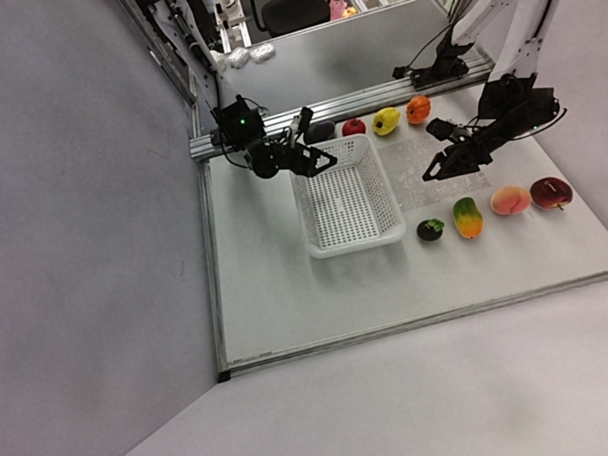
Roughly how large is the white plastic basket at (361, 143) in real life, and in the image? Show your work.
Actual span ≈ 26.4 cm
Edges: (296, 205), (390, 184)
Span in pixels = sqrt((390 - 296)^2 + (205 - 184)^2) = 96 px
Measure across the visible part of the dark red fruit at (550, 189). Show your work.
Actual span ≈ 8.9 cm
Edges: (549, 209), (552, 176)
Span in pixels = sqrt((552 - 549)^2 + (209 - 176)^2) = 33 px
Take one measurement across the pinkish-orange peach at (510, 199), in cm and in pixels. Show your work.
Actual span ≈ 7.7 cm
Edges: (510, 185), (510, 213)
Span in pixels = 213 - 185 = 28 px
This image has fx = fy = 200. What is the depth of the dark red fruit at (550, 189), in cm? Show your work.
Distance = focal length * actual span / span in pixels = 200 * 8.9 / 33 = 53.9 cm
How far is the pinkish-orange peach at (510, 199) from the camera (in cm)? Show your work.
Distance = focal length * actual span / span in pixels = 200 * 7.7 / 28 = 55.0 cm
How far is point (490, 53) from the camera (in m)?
0.749
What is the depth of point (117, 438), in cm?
29.7
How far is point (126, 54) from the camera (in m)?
0.567
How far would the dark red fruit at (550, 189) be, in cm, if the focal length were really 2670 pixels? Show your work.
Distance = focal length * actual span / span in pixels = 2670 * 8.9 / 33 = 720.1 cm
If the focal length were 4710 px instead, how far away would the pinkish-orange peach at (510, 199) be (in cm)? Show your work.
Distance = focal length * actual span / span in pixels = 4710 * 7.7 / 28 = 1295.2 cm
